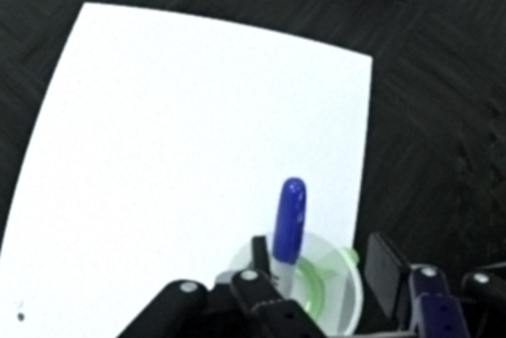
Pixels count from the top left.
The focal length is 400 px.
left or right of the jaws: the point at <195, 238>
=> Left.
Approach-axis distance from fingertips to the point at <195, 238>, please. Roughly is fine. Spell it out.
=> Thirteen centimetres.
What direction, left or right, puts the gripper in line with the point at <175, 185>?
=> Left.
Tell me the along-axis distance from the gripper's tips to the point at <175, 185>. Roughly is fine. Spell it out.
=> Sixteen centimetres.
